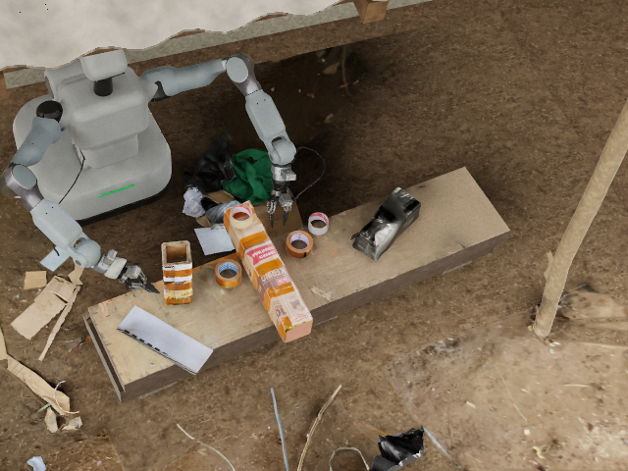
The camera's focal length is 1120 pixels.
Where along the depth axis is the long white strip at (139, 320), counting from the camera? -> 4.22 m
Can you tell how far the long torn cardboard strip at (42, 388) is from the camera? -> 4.35 m
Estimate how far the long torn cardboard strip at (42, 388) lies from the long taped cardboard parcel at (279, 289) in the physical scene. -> 1.00 m
